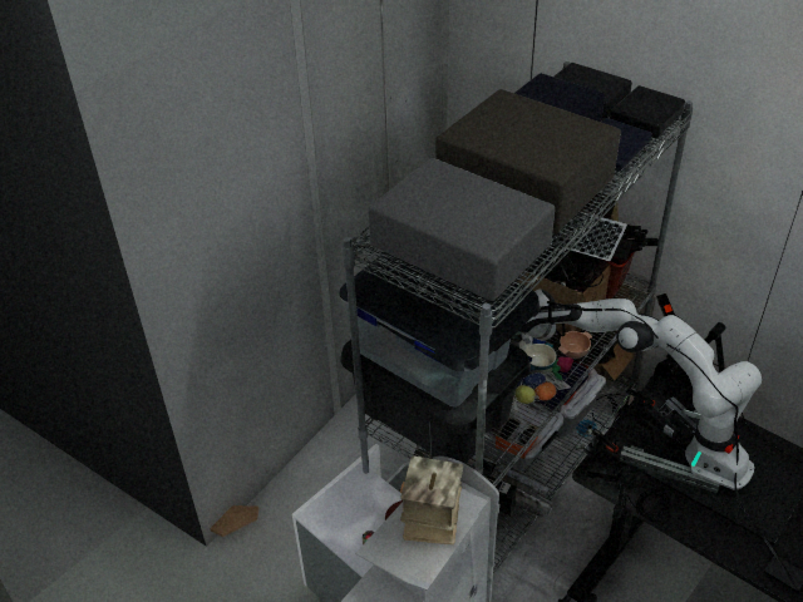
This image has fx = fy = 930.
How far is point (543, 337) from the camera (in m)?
3.318
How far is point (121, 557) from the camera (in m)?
3.863
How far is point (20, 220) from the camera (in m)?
3.118
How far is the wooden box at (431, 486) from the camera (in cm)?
280.4
